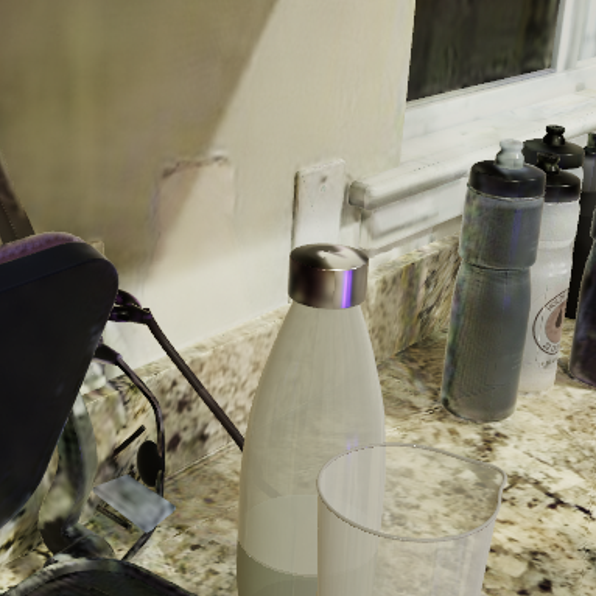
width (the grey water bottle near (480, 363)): 2.8 inches
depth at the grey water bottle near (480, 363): 40.4 inches
